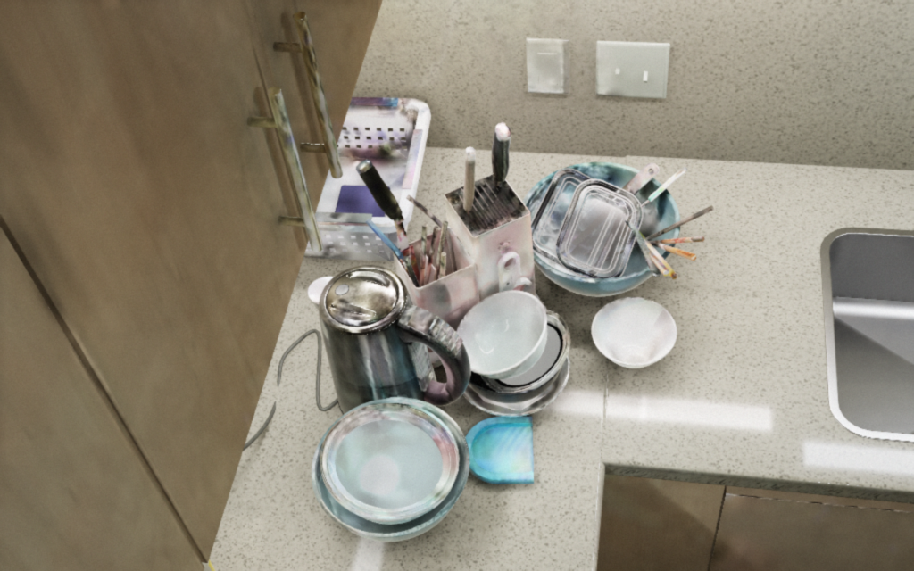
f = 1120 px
- How wide is the white bowl at column 631, row 342? Reply in plain English.
- Side to side, the width of the white bowl at column 631, row 342 is about 0.13 meters.
- From this photo, how wide is the pale blue plate at column 382, row 469? Reply in plain English.
- Width-wise, the pale blue plate at column 382, row 469 comes in at 0.19 meters.
